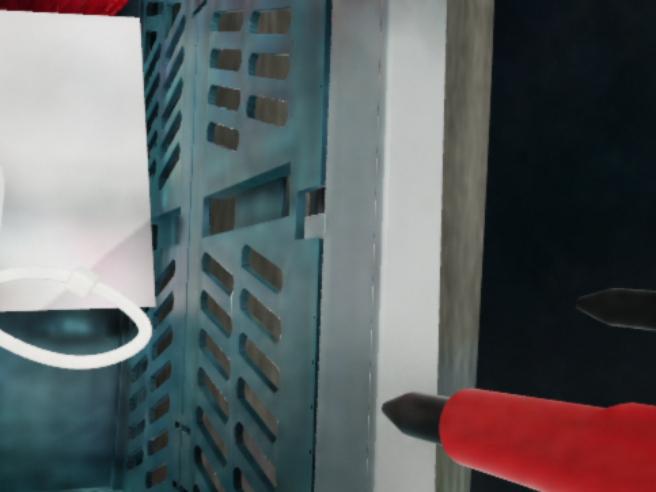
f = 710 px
How long would a straight line from pixel 618,91 to pixel 99,253 be in millimetres? Reply in plain English. -> The direct distance between pixel 618,91 and pixel 99,253 works out to 175 mm.
How far back from the lens is pixel 568,246 in millimetres? Reply in plain English. -> Pixel 568,246 appears at a camera distance of 253 mm.
I'd like the distance from the camera to pixel 99,253. Use millimetres. Reply in plain English. -> Measured from the camera, pixel 99,253 is 187 mm away.
